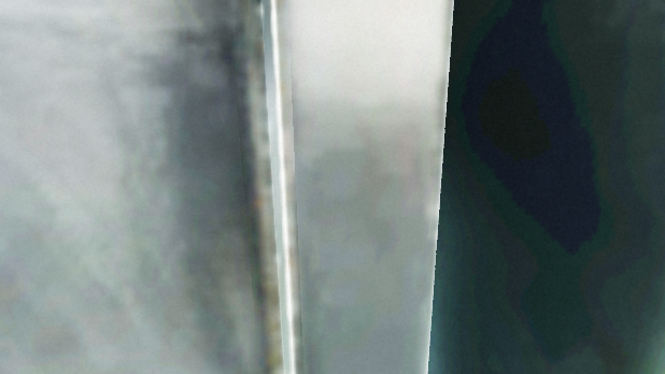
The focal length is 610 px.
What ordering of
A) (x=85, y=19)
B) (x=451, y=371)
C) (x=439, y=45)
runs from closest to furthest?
(x=439, y=45) < (x=85, y=19) < (x=451, y=371)

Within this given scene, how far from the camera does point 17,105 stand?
114 mm

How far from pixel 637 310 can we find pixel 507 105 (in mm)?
56

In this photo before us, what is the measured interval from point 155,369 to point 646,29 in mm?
130

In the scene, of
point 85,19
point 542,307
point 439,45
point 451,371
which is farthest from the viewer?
point 451,371

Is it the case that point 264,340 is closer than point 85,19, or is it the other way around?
point 85,19

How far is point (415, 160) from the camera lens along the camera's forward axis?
0.078m

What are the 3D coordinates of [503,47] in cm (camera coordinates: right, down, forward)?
(3.9, -3.2, 13.7)

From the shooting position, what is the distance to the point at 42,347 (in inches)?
5.43

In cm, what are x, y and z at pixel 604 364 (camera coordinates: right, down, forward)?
(6.7, 4.4, 15.0)

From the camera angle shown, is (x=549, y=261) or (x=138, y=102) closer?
(x=138, y=102)

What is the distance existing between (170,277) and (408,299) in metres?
0.066

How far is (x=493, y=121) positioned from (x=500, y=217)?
2.5 cm

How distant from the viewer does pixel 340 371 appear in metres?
0.091

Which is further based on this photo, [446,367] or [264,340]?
[446,367]

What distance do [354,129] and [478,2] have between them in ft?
0.256

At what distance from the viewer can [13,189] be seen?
121 mm

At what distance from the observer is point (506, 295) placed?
161 millimetres

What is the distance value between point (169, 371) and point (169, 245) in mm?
35

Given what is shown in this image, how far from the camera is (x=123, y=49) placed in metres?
0.112

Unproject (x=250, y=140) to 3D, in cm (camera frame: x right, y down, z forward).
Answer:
(-1.7, -0.9, 12.2)

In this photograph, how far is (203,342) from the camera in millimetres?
143

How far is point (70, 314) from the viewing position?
0.443 ft
